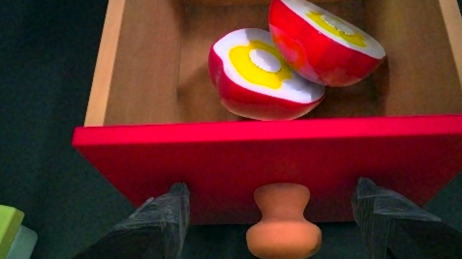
What's the distance from the claw tips to the spot at pixel (248, 101)? No need to be exact.
5 cm
How deep is the toy food at (299, 27) relative to the fingertips, in the gripper's pointing direction? No need to be exact.
6 cm
So is the toy food at (299, 27) left of the fingers, or right of them?
Right
